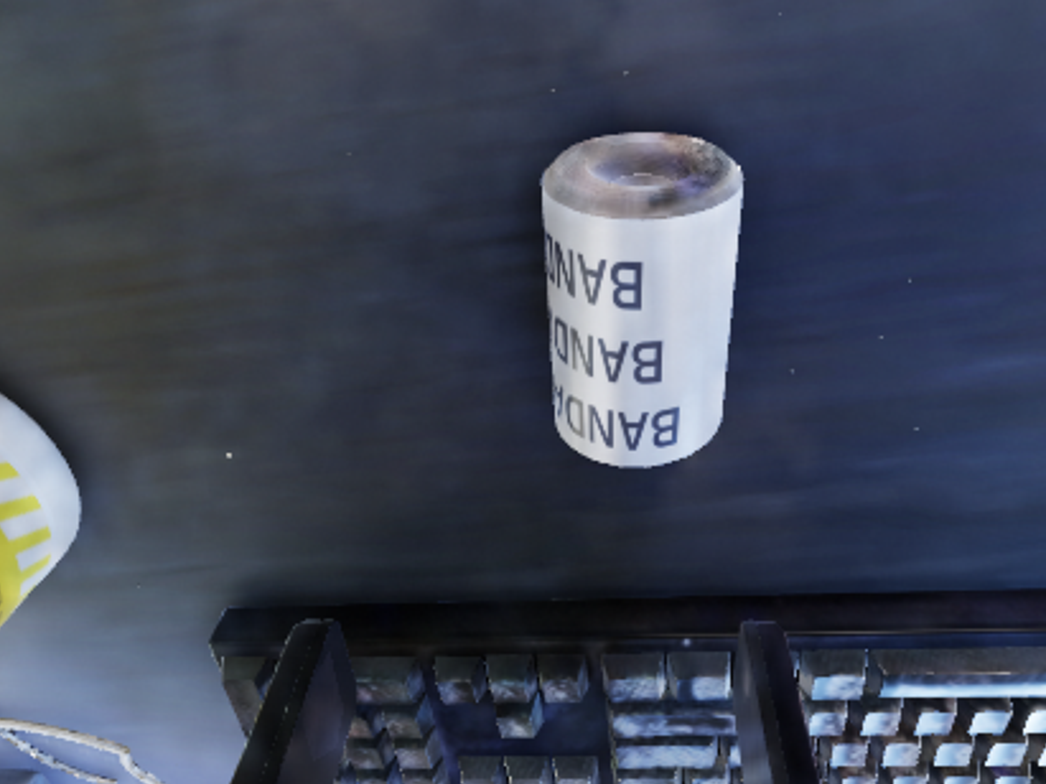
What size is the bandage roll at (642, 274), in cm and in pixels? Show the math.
Physical size: about 8.3 cm
Edge pixels: (642, 133), (642, 465)
Size in the image = 465 - 133 = 332 px
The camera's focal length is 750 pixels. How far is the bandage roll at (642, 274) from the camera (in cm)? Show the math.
Depth = focal length * physical size / size in the image = 750 * 8.3 / 332 = 18.8 cm
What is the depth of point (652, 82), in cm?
18.5
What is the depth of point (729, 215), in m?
0.17
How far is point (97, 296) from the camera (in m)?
0.22
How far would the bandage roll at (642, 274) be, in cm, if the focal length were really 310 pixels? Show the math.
Depth = focal length * physical size / size in the image = 310 * 8.3 / 332 = 7.8 cm
